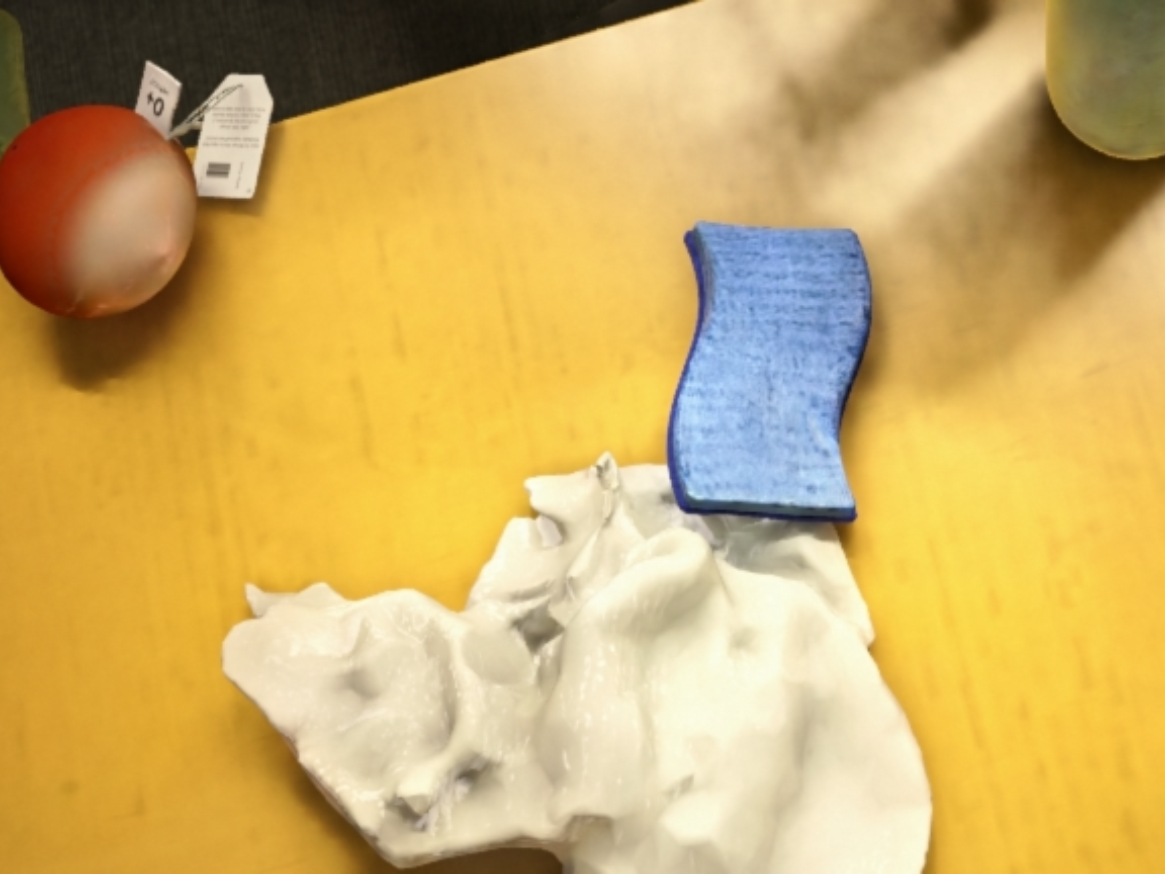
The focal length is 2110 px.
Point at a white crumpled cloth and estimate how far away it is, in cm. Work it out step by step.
Position in the image: (490, 721)
Edges: (222, 662), (875, 662)
Span in the image = 875 − 222 = 653 px
True span ≈ 23.0 cm
Distance from the camera = focal length × true span / span in the image = 2110 × 23.0 / 653 = 74.3 cm
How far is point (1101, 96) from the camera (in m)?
0.733
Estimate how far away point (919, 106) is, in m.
0.810
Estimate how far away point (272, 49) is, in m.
1.700
